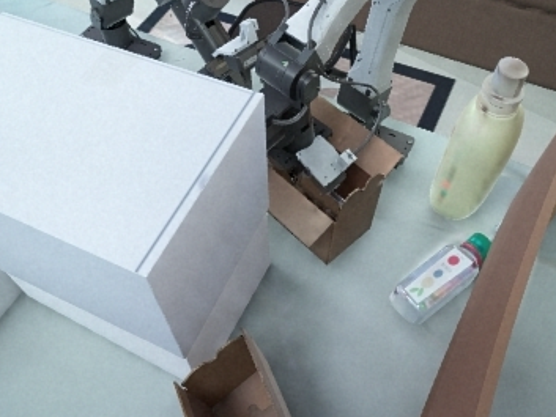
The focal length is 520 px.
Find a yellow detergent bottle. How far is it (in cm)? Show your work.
Position in the image: (467, 188)
Edges: (447, 142), (502, 170)
Span in pixels = sqrt((502 - 447)^2 + (170 - 142)^2) = 62 px
True span: about 9.4 cm
Distance = focal length * true span / span in pixels = 520 * 9.4 / 62 = 78.8 cm
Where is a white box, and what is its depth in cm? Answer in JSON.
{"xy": [155, 211], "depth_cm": 46.0}
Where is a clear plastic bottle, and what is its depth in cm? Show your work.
Position in the image: (441, 268)
Edges: (429, 258), (458, 294)
Span in pixels = sqrt((458 - 429)^2 + (294 - 258)^2) = 46 px
True span: about 7.0 cm
Distance = focal length * true span / span in pixels = 520 * 7.0 / 46 = 79.1 cm
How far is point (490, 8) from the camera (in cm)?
165.6
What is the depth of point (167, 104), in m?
0.530
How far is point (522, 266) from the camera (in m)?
0.343
